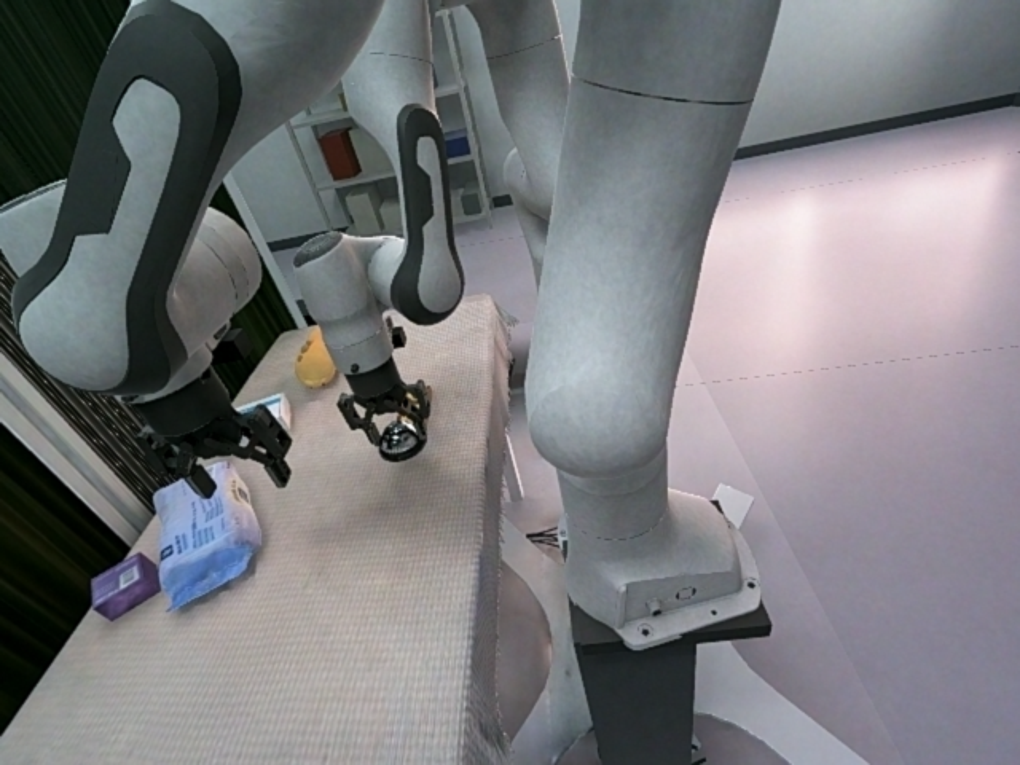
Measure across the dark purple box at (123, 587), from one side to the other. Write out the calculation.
True size: about 7.2 cm
Edge pixels: (112, 567), (135, 607)
Size in the image = sqrt((135 - 112)^2 + (607 - 567)^2) = 46 px
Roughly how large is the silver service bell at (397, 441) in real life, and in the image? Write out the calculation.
True size: about 7.6 cm
Edge pixels: (379, 441), (426, 441)
Size in the image = 426 - 379 = 47 px
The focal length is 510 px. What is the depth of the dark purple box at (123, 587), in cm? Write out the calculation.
Distance from the camera = focal length * true size / size in the image = 510 * 7.2 / 46 = 79.8 cm
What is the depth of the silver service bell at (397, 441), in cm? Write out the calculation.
Distance from the camera = focal length * true size / size in the image = 510 * 7.6 / 47 = 82.5 cm
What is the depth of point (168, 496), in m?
0.84
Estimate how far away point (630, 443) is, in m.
0.33
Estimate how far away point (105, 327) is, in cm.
31.3
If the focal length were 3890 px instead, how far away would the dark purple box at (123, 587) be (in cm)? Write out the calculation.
Distance from the camera = focal length * true size / size in the image = 3890 * 7.2 / 46 = 608.9 cm
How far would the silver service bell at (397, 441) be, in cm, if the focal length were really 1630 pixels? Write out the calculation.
Distance from the camera = focal length * true size / size in the image = 1630 * 7.6 / 47 = 263.6 cm
